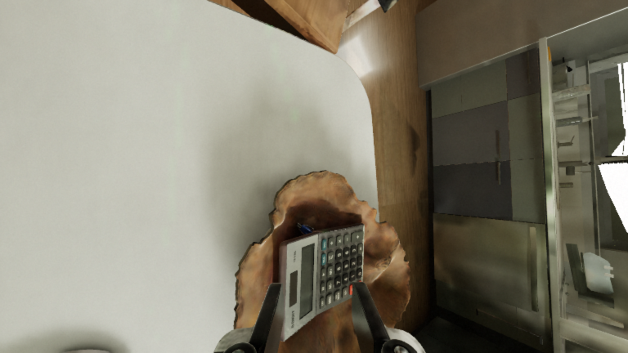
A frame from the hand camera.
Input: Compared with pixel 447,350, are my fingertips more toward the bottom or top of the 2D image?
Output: Top
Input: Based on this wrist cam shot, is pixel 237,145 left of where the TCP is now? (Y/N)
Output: Y
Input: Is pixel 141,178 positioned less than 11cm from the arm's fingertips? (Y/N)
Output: N
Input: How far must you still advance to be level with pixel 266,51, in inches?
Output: 6.2in
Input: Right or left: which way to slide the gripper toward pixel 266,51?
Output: Left
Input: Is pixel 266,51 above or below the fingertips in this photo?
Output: Above
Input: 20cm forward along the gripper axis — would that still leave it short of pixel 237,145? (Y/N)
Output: N
